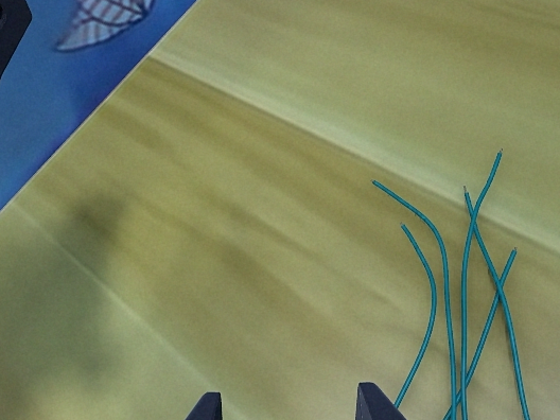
[request] How far apart, point to point, are point (472, 109) and the teal blue wire at (424, 263)? Measure in centimetres. No need to be exact.
[reply] 9 cm.
[request] Depth of point (257, 313) from the viewer? Measure in centimetres. No need to be exact.
[reply] 29 cm.
[request] point (439, 24) or point (346, 254) nearer to camera
[reply] Point (346, 254).
[request] Tell me how far into the scene point (472, 109) sits, measured from the camera. Measure in centimetres. No need to be exact.
[reply] 30 cm.
[request] Work out how far the teal blue wire at (424, 263) is from the camera's viewpoint. Measure in centimetres. No need to be exact.
[reply] 27 cm.
